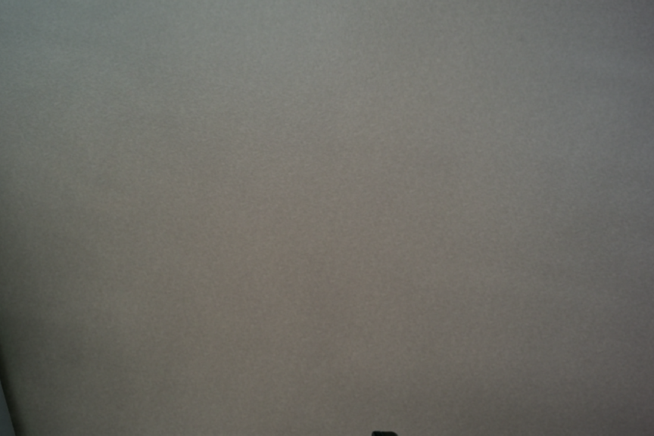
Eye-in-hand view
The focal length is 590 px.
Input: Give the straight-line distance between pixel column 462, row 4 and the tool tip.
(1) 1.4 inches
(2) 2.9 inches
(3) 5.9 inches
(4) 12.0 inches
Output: 4
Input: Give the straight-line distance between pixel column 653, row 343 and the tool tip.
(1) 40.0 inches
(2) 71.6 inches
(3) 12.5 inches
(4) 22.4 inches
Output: 3
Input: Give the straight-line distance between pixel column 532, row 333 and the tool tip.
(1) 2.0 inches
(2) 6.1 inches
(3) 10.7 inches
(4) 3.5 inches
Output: 3
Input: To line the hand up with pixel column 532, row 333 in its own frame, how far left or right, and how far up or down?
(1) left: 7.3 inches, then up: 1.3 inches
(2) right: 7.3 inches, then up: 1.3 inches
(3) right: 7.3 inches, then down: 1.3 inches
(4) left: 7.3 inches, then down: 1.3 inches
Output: 3
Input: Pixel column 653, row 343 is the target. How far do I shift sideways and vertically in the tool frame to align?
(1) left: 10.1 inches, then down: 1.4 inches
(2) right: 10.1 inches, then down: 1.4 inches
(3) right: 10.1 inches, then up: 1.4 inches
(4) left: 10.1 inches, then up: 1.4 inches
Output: 2
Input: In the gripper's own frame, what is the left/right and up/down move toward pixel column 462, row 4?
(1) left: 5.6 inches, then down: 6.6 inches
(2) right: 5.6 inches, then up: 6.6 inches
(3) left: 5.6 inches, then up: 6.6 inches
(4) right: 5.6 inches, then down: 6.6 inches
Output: 2
